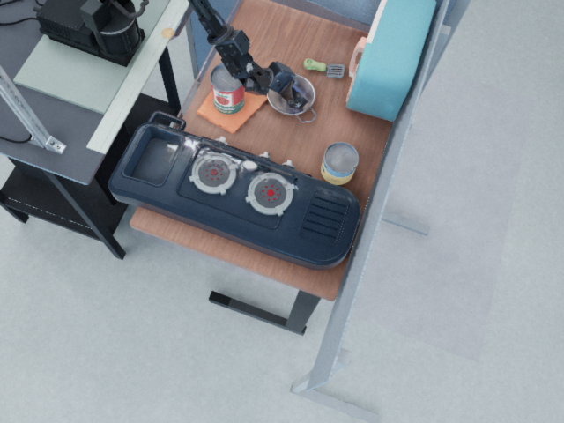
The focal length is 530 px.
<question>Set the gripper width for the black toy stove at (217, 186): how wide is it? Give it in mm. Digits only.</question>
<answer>167</answer>
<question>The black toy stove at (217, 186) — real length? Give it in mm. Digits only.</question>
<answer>449</answer>
